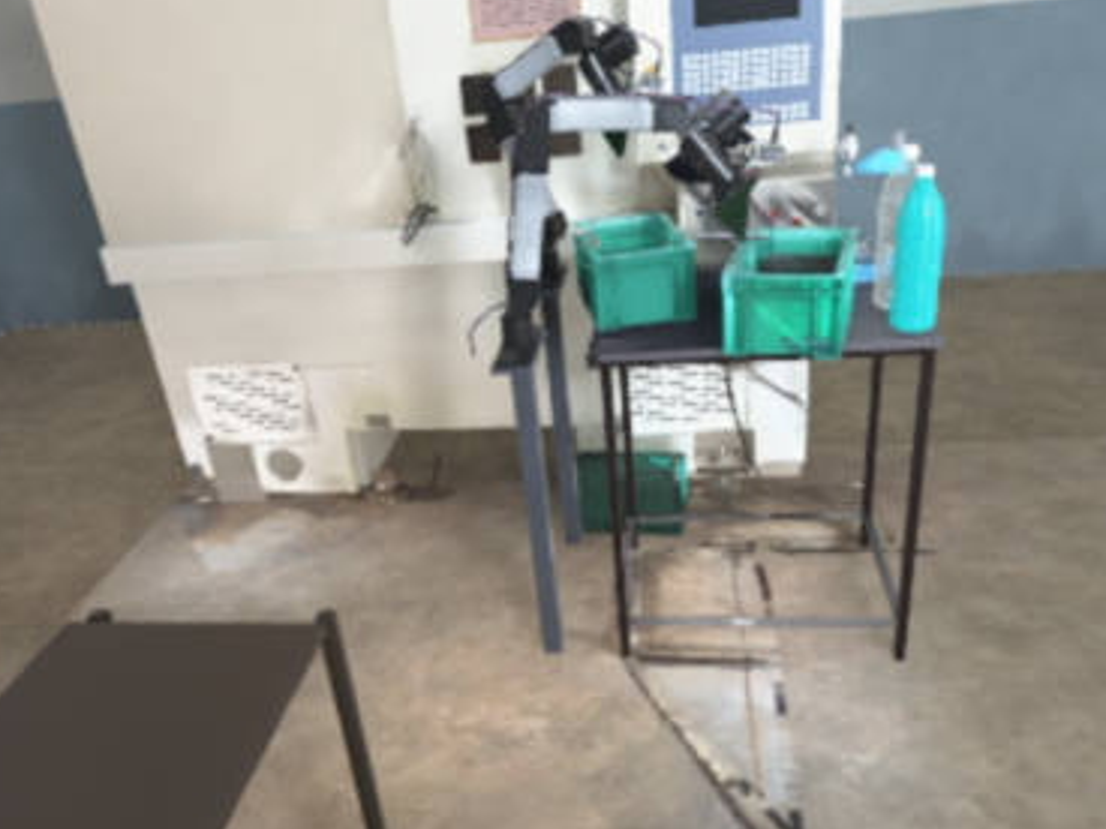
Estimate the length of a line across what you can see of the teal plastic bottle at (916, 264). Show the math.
Actual size ≈ 27.3 cm
Edge pixels: (910, 333), (924, 177)
Apparent size = √((924 − 910)² + (333 − 177)²) = 157 px
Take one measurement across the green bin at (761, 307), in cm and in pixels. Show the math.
Actual size ≈ 22.9 cm
Edge pixels: (724, 287), (853, 295)
Apparent size = √((853 − 724)² + (295 − 287)²) = 129 px
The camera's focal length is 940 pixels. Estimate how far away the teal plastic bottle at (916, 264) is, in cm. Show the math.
Distance = focal length × actual size ÷ apparent size = 940 × 27.3 ÷ 157 = 163.5 cm
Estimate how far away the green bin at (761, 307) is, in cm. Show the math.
Distance = focal length × actual size ÷ apparent size = 940 × 22.9 ÷ 129 = 166.9 cm
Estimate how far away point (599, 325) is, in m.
1.896
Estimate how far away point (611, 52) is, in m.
1.920
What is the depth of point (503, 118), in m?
2.085
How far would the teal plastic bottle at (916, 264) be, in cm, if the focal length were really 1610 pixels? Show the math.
Distance = focal length × actual size ÷ apparent size = 1610 × 27.3 ÷ 157 = 280.0 cm
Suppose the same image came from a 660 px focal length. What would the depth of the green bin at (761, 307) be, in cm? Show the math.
Distance = focal length × actual size ÷ apparent size = 660 × 22.9 ÷ 129 = 117.2 cm
